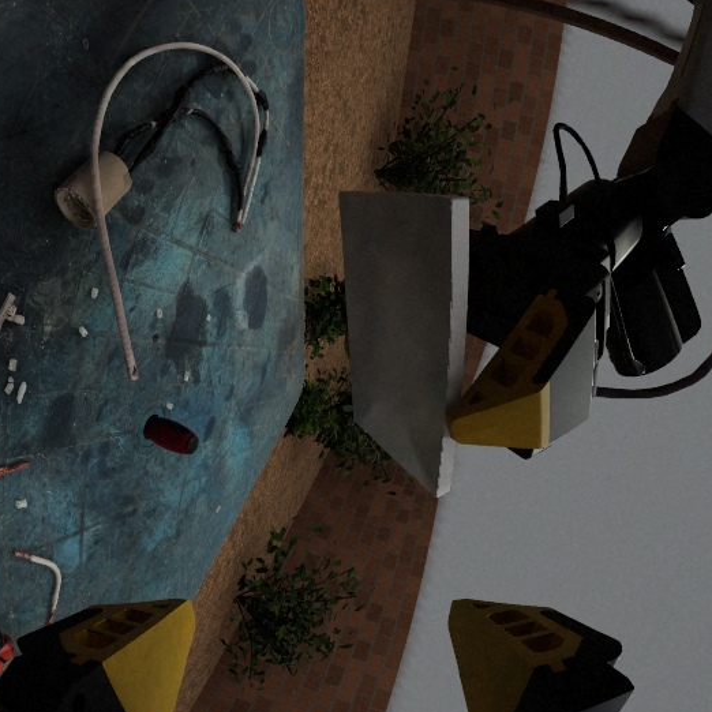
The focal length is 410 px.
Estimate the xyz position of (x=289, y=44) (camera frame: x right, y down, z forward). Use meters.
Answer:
(-0.073, -0.371, 0.379)

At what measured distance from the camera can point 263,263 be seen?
521 millimetres

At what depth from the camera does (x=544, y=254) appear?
0.159 meters

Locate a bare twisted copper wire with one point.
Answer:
[23, 464]

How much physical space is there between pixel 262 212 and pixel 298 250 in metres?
0.161

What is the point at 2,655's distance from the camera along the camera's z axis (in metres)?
0.162

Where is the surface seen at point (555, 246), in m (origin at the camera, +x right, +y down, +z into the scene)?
(0.091, -0.049, 0.164)

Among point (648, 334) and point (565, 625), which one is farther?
point (648, 334)

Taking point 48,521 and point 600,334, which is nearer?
point 600,334

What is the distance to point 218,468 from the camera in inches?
21.98

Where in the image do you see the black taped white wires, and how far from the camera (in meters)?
[223, 138], 0.327 meters

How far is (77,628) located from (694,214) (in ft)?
1.134

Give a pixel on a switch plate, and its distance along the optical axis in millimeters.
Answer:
(381, 233), 149 millimeters

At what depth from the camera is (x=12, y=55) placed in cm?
11.3

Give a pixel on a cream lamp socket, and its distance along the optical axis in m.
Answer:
(79, 213), 0.201 m

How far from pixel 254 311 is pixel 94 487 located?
0.316 metres

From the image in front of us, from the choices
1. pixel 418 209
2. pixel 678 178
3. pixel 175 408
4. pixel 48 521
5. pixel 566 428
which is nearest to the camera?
pixel 418 209

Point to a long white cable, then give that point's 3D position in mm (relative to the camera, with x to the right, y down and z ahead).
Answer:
(191, 45), at (-126, -243, 233)

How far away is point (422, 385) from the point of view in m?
0.155

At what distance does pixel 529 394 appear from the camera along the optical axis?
129 mm

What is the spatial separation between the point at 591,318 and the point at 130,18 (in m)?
0.318

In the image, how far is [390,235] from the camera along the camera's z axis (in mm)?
145
